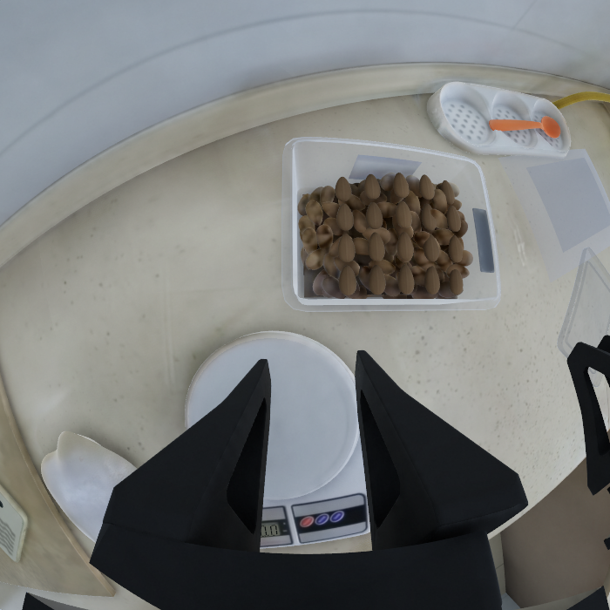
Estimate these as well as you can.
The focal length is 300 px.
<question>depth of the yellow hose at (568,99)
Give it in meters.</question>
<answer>The yellow hose at (568,99) sits about 0.282m away.</answer>
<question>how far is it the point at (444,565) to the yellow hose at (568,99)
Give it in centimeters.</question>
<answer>Somewhere around 61.2cm.</answer>
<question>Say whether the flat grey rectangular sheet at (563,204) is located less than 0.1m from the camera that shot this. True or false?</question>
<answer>False.</answer>
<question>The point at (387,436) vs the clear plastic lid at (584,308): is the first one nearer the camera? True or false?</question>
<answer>True.</answer>
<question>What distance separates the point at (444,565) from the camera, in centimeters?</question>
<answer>About 3.1cm.</answer>
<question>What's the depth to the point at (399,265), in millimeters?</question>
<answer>237mm.</answer>
